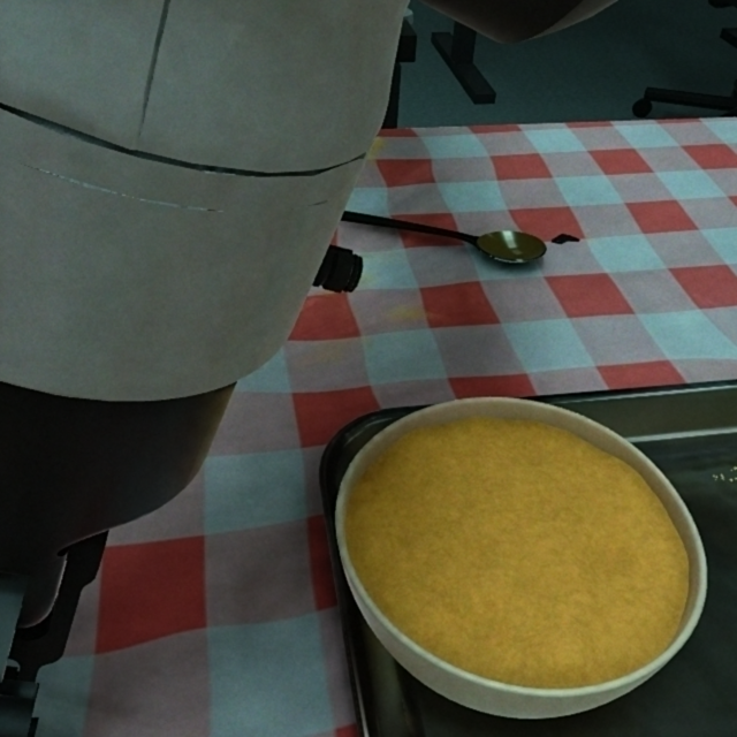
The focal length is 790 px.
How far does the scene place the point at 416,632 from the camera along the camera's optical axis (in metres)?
0.238

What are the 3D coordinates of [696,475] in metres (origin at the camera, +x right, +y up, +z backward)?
(0.147, -0.048, -0.357)

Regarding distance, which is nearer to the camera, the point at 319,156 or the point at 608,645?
the point at 319,156

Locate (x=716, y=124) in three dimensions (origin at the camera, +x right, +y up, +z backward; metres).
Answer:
(0.290, 0.203, -0.661)

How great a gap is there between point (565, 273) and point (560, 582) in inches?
10.37

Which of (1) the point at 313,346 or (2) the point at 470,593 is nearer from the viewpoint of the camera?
(2) the point at 470,593

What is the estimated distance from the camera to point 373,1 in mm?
109

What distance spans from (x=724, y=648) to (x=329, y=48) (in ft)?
0.889

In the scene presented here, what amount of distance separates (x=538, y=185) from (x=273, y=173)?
1.575 feet

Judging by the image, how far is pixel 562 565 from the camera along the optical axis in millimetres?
259

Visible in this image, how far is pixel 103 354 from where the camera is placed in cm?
12.4

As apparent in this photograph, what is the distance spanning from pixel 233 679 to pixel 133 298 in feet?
0.647

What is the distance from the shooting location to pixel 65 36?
9.4 centimetres

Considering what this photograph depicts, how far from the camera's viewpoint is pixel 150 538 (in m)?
0.319

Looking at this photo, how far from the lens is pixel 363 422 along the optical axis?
13.71 inches

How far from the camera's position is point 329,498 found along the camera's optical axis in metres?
0.315

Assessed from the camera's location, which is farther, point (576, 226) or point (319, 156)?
point (576, 226)
